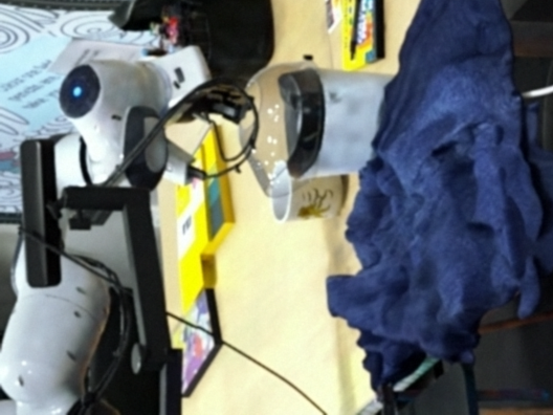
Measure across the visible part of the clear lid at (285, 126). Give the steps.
Actual size: about 18.0 cm
Edge pixels: (284, 62), (287, 194)
Apparent size = sqrt((287 - 284)^2 + (194 - 62)^2) = 132 px
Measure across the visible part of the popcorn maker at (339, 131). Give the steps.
Actual size: about 14.8 cm
Edge pixels: (329, 174), (354, 70)
Apparent size = sqrt((354 - 329)^2 + (174 - 70)^2) = 107 px
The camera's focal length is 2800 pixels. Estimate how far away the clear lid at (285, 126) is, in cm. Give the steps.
Distance = focal length * actual size / apparent size = 2800 * 18.0 / 132 = 381.8 cm
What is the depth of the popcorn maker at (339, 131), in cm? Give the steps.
Distance = focal length * actual size / apparent size = 2800 * 14.8 / 107 = 387.3 cm
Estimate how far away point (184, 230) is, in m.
4.90
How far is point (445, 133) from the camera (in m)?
3.77
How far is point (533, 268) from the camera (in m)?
3.65
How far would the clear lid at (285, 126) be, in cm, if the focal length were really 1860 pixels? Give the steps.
Distance = focal length * actual size / apparent size = 1860 * 18.0 / 132 = 253.6 cm
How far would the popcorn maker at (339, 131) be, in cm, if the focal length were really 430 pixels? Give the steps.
Distance = focal length * actual size / apparent size = 430 * 14.8 / 107 = 59.5 cm
